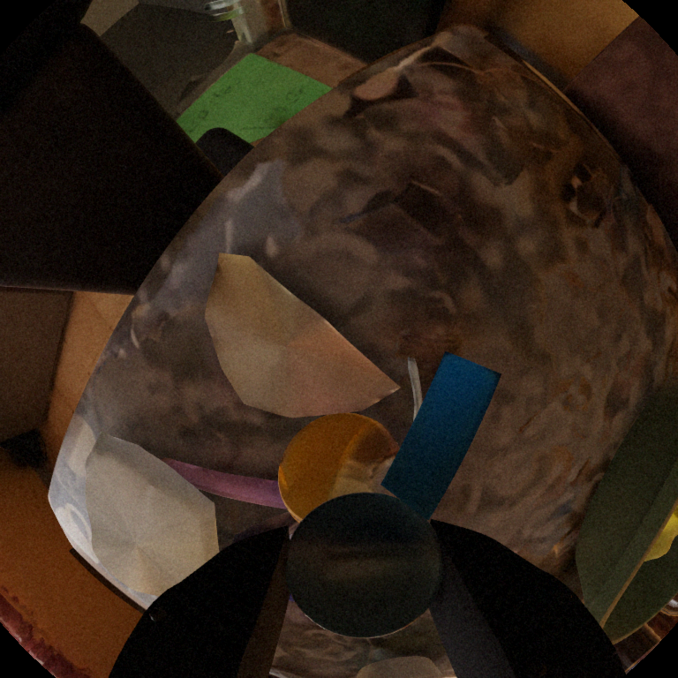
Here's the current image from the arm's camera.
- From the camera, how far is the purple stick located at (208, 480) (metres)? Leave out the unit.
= 0.155
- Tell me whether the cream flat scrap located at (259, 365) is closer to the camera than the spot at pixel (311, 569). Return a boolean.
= false
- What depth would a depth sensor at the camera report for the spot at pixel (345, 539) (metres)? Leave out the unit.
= 0.090
